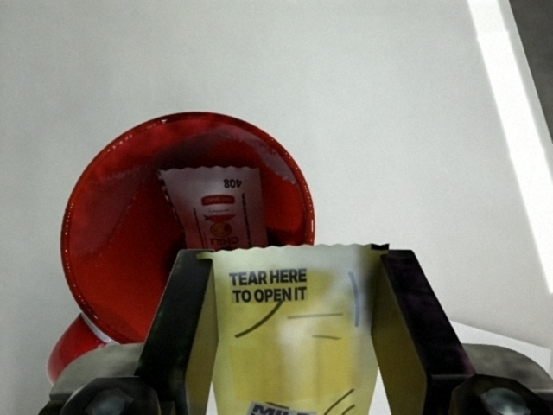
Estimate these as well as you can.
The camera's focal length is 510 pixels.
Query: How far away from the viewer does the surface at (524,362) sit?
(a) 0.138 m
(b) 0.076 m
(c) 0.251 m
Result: b
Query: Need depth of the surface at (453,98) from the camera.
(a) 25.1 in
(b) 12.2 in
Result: b
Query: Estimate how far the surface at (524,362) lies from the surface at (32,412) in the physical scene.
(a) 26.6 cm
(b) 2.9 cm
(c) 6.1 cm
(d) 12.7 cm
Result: a
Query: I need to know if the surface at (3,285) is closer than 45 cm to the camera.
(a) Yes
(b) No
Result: a
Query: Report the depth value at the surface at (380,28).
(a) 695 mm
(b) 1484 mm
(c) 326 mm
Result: c
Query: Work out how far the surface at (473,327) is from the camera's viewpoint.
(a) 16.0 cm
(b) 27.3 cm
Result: b
